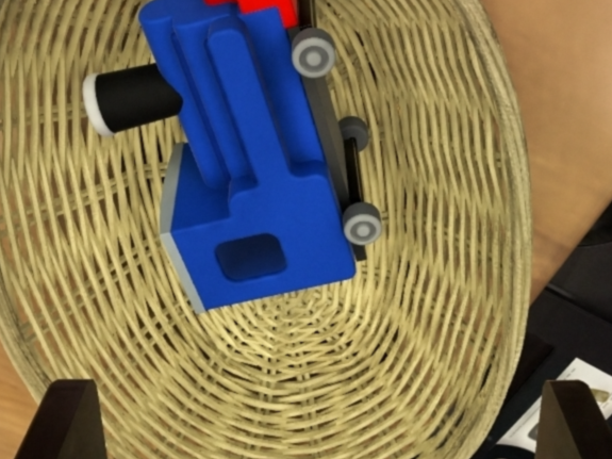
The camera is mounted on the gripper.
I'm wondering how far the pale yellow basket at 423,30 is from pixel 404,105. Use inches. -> 1.3 in
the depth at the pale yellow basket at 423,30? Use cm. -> 26.3 cm
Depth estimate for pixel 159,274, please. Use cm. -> 32.9 cm
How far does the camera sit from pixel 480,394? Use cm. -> 30.1 cm
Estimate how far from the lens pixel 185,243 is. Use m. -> 0.263 m
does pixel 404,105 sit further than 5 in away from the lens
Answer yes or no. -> yes
